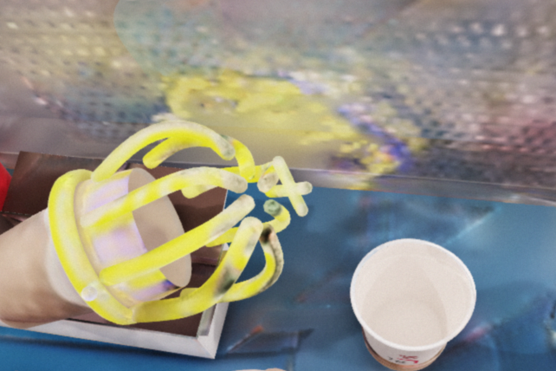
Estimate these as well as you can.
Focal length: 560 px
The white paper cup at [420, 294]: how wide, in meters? Maybe 0.068 m.
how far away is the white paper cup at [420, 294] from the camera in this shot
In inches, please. Its depth is about 14.8 in.
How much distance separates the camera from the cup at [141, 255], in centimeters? Depth: 29.2 cm.
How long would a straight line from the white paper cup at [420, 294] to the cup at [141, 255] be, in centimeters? Roughly 18.3 cm in a straight line.
